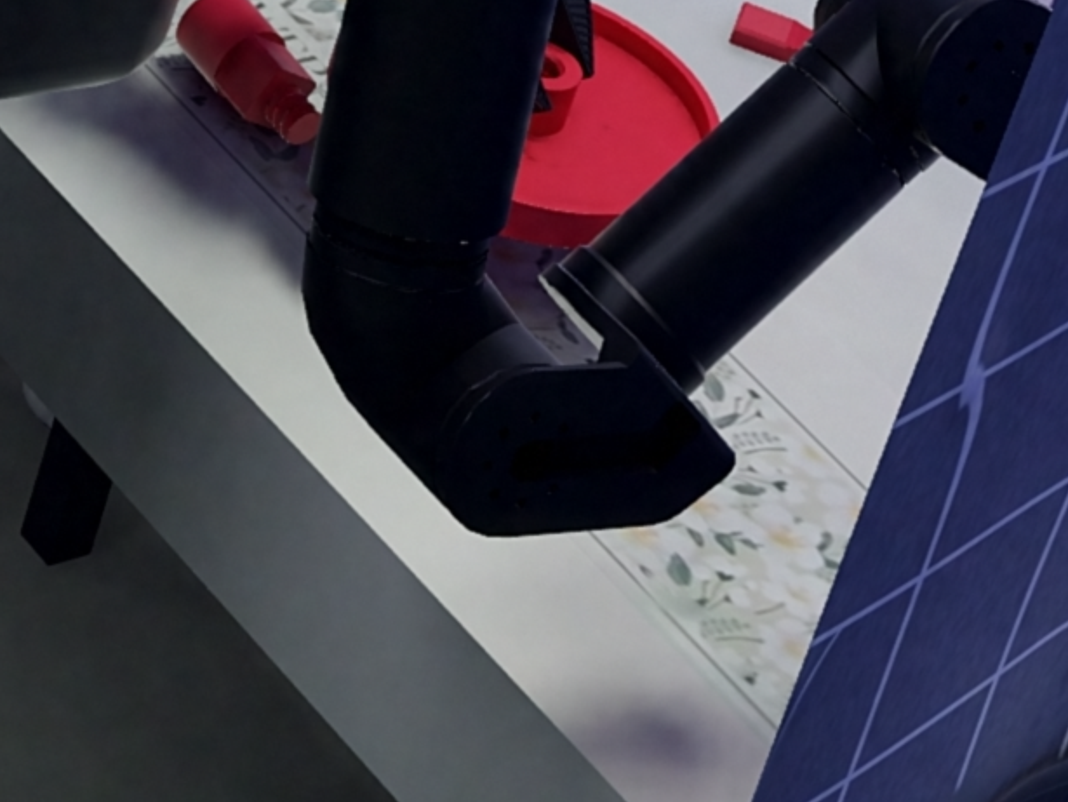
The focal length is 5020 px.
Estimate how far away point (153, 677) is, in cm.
329.0
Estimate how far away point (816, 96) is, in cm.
213.8
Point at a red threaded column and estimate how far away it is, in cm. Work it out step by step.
Position in the image: (270, 93)
Opposite edges: (194, 0), (312, 137)
Apparent size = √((312 - 194)² + (137 - 0)²) = 181 px
Actual size ≈ 9.6 cm
Distance from the camera = focal length · actual size / apparent size = 5020 · 9.6 / 181 = 266.3 cm
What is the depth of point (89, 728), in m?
3.233
